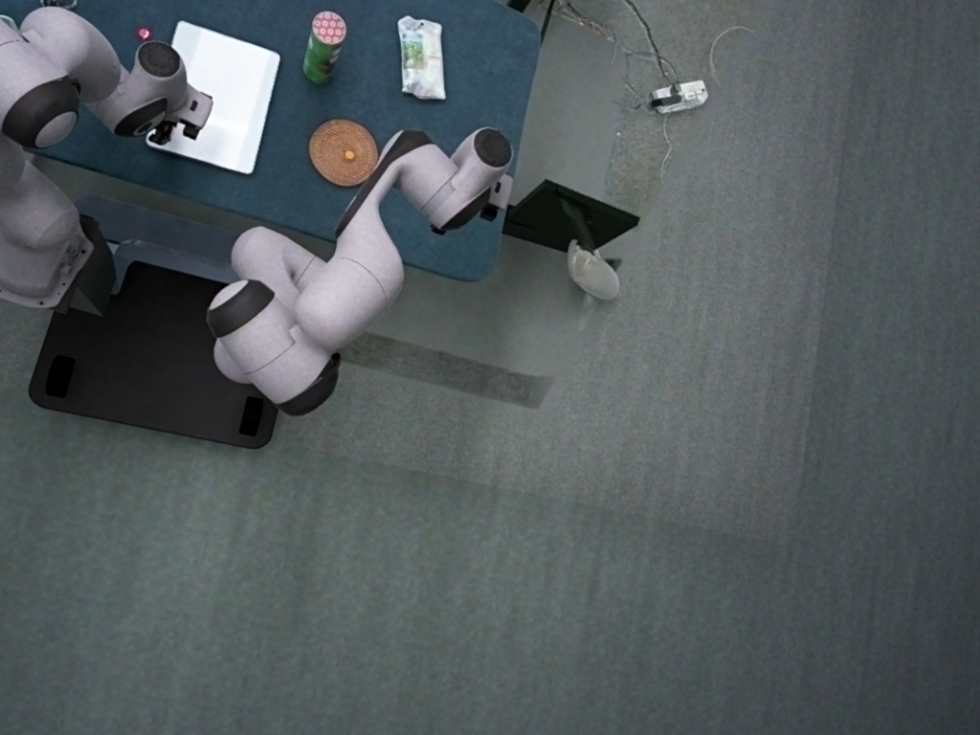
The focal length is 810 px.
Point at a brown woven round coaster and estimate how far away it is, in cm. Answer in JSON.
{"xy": [331, 158], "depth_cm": 186.6}
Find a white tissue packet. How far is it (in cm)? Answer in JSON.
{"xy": [418, 66], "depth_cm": 193.1}
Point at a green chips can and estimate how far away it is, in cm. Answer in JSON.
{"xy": [321, 66], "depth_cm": 179.5}
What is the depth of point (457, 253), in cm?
195.1
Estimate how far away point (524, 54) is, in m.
2.060
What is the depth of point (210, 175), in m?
1.783
